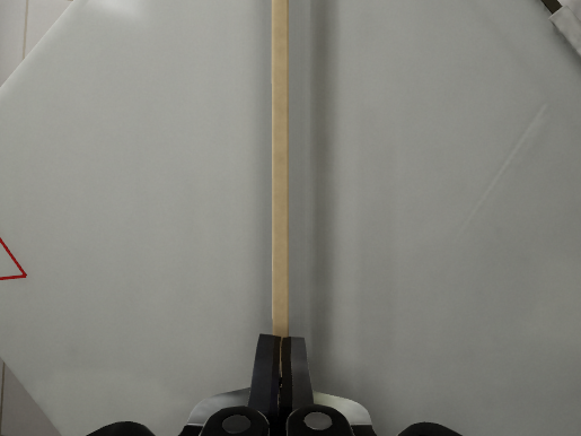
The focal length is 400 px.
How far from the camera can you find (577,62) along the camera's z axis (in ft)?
0.34

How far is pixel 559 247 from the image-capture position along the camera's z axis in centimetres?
11.2

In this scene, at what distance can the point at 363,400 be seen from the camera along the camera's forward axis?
13.0 cm

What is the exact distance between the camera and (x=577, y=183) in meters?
0.11

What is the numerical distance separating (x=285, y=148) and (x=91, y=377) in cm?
11.5

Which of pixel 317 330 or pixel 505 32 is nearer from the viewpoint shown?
pixel 505 32

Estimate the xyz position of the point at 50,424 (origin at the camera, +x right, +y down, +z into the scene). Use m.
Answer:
(-0.248, 0.212, 0.412)

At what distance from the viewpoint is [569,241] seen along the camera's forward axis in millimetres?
111

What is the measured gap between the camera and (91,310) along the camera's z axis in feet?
0.48

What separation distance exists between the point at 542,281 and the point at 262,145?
0.297ft

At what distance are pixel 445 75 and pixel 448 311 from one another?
6.8 centimetres

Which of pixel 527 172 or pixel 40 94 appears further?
pixel 40 94

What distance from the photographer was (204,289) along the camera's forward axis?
0.443ft

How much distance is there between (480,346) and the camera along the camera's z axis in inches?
4.72

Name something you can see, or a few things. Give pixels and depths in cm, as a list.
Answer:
- thin wooden skewer [282,63]: 10.5 cm

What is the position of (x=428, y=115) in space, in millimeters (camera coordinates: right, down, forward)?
(39, -29, 113)

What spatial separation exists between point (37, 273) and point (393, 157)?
133 millimetres
